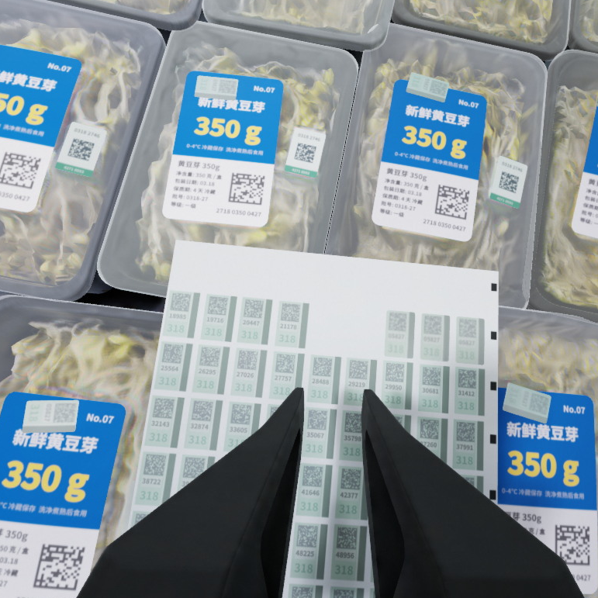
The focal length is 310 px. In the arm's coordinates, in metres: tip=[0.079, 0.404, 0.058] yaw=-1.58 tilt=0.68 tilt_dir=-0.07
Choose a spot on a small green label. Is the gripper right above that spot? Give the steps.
Small green label: at (405, 323)
Where the gripper would land: (328, 395)
Offset right in the picture ≈ 0.040 m
Offset up in the picture ≈ 0.039 m
Picture right, in the arm's axes = (cos(yaw), sin(yaw)) = (cos(-1.58), sin(-1.58)) = (-0.009, -1.000)
Picture up, in the arm's axes = (-sin(yaw), cos(yaw)) = (1.000, -0.009)
Move = offset right × picture right + offset up × picture up = 0.040 × (-0.009, -1.000) + 0.039 × (1.000, -0.009) = (0.039, -0.040) m
New position = tip + move = (0.079, 0.404) + (0.039, -0.040) = (0.118, 0.364) m
Distance to move = √(0.039² + (-0.040)²) = 0.056 m
Lined up (within 0.02 m)? 0.056 ≥ 0.02, so no
